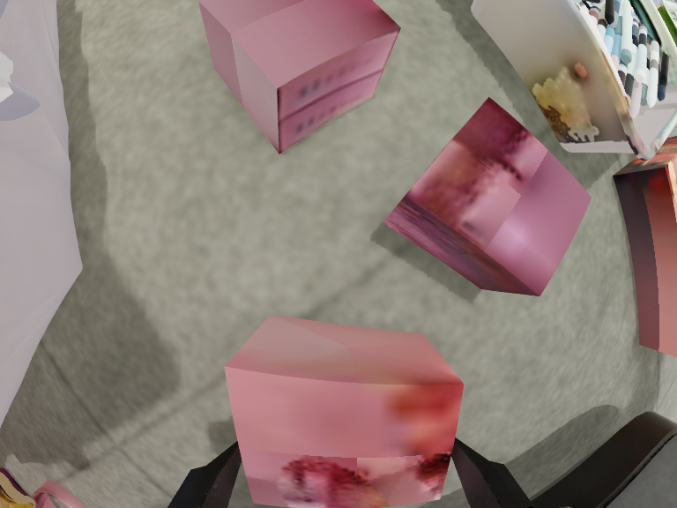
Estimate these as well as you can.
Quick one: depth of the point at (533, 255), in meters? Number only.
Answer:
0.106
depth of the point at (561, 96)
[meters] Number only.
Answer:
0.138
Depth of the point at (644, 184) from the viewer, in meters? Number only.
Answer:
0.146
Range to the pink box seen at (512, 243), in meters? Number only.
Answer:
0.105
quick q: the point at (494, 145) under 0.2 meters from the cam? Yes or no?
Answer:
Yes.
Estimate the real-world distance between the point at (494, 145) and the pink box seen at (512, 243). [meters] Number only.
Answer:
0.040
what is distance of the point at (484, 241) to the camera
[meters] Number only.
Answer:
0.104
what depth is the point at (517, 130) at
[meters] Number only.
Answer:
0.104
